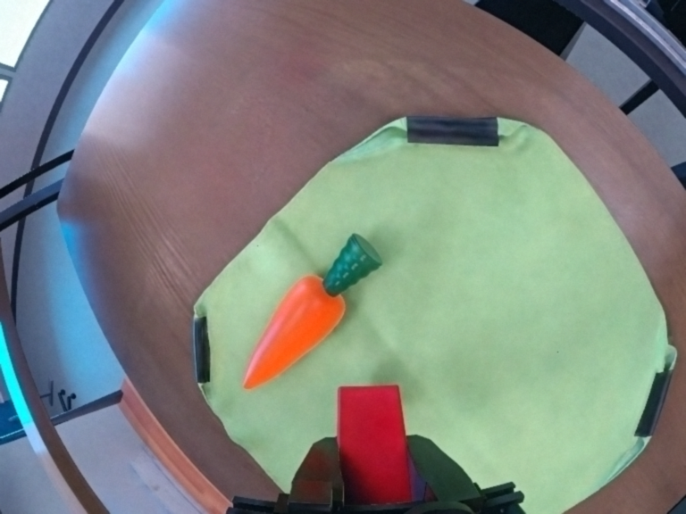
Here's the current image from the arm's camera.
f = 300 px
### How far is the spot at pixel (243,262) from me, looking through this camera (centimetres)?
18

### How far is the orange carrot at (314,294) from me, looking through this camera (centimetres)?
14

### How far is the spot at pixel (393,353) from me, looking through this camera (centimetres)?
15

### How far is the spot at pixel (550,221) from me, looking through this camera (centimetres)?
13

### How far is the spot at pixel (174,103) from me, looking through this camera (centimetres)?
21

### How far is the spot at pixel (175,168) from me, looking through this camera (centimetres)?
21

